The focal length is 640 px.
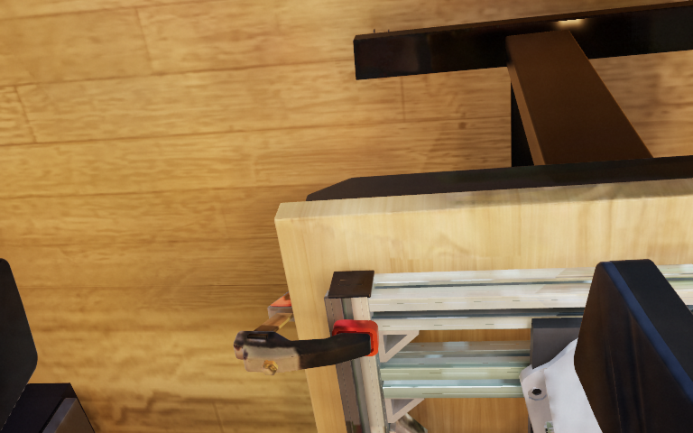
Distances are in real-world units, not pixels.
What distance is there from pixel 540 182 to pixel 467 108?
2.384 feet

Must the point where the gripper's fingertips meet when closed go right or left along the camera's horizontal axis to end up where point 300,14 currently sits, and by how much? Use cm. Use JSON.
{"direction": "left", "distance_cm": 8.3}

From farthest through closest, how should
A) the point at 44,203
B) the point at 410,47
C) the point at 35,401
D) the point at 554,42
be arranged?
the point at 35,401
the point at 44,203
the point at 410,47
the point at 554,42

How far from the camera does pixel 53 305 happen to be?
66.92 inches

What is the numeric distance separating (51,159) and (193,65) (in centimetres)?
43.4

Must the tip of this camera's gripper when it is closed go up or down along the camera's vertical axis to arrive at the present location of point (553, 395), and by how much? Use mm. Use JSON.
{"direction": "down", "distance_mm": 138}

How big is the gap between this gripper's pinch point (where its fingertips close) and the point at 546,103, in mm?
707

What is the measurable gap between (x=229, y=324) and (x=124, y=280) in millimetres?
287

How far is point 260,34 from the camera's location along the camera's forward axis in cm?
124.9

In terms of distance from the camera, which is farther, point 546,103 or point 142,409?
point 142,409

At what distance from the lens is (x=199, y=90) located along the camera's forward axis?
1.33m

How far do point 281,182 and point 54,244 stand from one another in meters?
0.63

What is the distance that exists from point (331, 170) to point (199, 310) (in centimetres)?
55.1

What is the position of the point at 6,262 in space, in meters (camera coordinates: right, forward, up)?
(-0.049, 0.092, -0.007)

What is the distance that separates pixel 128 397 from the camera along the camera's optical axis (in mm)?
1853

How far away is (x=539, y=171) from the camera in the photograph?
0.59 m

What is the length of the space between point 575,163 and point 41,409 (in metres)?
1.69

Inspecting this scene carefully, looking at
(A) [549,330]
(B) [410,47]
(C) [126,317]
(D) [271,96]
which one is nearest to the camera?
(A) [549,330]

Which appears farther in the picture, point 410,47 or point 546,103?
point 410,47

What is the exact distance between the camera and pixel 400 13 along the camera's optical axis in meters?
1.19

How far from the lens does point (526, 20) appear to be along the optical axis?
1.06 m

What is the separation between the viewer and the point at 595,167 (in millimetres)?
585

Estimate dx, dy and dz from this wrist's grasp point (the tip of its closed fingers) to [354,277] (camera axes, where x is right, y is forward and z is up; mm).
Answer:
(13, 465, -47)

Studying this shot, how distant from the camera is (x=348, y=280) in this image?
56.9 centimetres

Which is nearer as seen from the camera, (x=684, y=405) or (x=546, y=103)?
(x=684, y=405)

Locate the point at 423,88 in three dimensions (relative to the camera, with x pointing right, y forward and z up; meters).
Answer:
(0.152, 1.263, 0.252)

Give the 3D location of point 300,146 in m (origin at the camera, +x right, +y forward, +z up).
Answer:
(-0.099, 1.364, 0.149)
